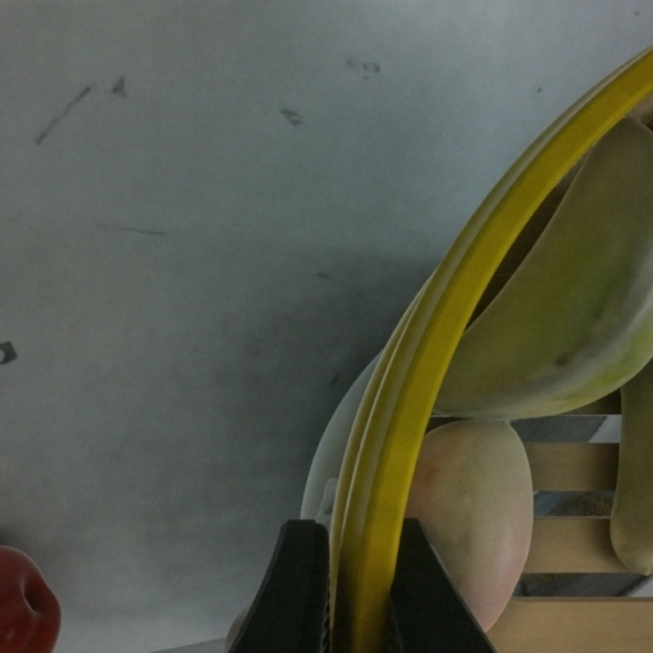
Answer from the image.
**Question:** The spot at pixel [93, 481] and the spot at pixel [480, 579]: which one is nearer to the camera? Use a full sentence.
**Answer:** Looking at the spot at pixel [93, 481] and the spot at pixel [480, 579], what sits nearer the lens is the spot at pixel [480, 579].

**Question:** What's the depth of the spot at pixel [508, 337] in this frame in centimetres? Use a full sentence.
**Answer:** Looking through the camera, the spot at pixel [508, 337] is about 10.2 cm away.

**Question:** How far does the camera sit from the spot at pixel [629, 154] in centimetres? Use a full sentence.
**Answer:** The spot at pixel [629, 154] appears at a camera distance of 9.8 cm.

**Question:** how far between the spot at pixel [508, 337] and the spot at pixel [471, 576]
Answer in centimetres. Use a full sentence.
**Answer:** distance from the spot at pixel [508, 337] to the spot at pixel [471, 576] is roughly 3.6 cm

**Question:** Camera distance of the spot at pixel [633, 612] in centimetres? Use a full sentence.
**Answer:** The distance between the lens and the spot at pixel [633, 612] is 11.4 cm.

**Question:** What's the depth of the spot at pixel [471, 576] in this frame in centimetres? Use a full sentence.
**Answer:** As far as I can tell, the spot at pixel [471, 576] is 9.3 cm from the camera.

